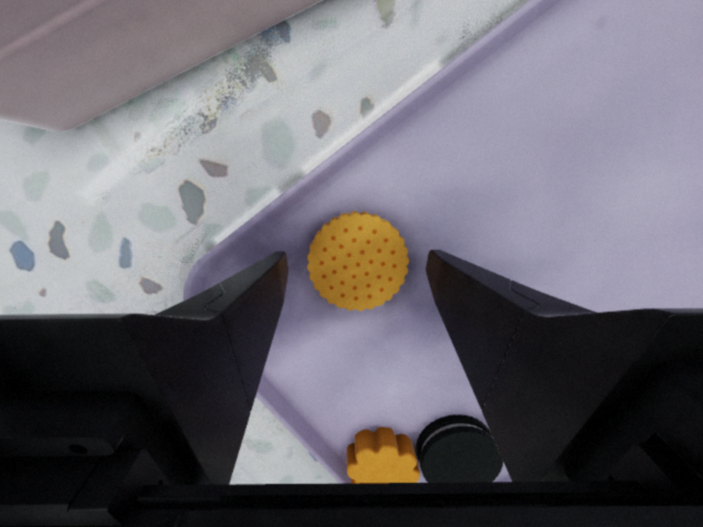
does the round cookie near (369, 251) sit further than 0.052 metres away from the lens Answer: Yes
What's the camera's distance to the surface at (492, 250)? Round it. Answer in a sentence. Answer: It's roughly 0.13 metres from the lens.
How far apart are the round cookie near (369, 251) and the surface at (492, 250) in real space, point to point? Round it. Tell me briefly. Answer: Best guess: 0.06 metres.
Between the surface at (593, 269) and the surface at (696, 7), what's the distance? Round it. Tell me briefly. Answer: About 0.11 metres, straight-line.
Distance of the surface at (219, 251) from camera < 0.09 metres? Answer: No
Estimate the camera's range to the surface at (593, 269). Round it. Answer in a sentence. Answer: The camera is 0.14 metres from the surface at (593, 269).
Has the surface at (9, 294) got more than 0.08 metres of space between it and the camera? Answer: Yes
